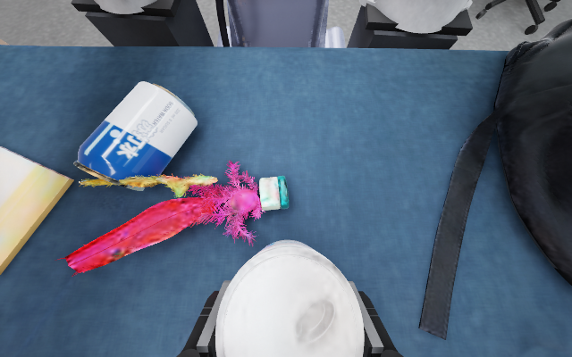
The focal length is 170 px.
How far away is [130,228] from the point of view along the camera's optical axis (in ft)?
0.51

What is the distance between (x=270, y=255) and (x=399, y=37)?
399 millimetres

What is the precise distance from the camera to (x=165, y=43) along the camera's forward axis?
0.33 metres

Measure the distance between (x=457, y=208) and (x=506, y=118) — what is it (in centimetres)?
14.3

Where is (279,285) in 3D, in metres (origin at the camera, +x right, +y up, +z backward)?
(-0.003, -0.052, -0.083)

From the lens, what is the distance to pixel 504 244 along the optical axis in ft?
0.63

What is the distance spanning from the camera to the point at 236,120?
0.771 feet

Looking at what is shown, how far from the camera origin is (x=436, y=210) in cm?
20.3

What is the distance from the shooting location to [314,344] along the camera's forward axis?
0.248ft

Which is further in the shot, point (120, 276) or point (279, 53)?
point (279, 53)

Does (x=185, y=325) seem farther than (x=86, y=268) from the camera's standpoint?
Yes

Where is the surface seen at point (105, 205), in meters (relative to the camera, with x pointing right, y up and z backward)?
(-0.217, -0.033, -0.202)

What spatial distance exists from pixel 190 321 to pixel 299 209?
0.16m

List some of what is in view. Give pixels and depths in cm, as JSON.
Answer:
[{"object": "black backpack", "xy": [533, 168], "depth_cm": 19.2}, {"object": "colourful feather shuttlecock", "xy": [162, 220], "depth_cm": 16.2}]

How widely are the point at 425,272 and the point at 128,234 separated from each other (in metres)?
0.30

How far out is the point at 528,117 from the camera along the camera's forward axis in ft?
0.67

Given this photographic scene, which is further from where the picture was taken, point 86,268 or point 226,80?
point 226,80

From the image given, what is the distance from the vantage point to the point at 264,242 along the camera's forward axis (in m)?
0.19
